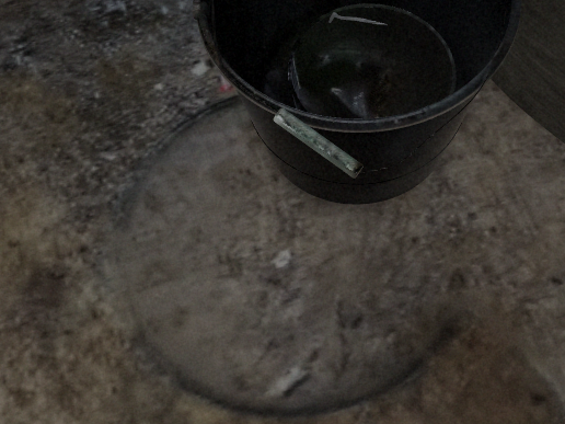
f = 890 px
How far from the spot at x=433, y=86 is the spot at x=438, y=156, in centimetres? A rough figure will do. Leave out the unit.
8
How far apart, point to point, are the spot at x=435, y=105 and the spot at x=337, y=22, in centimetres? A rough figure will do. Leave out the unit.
25
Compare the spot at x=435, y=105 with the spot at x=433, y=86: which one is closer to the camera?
spot at x=435, y=105
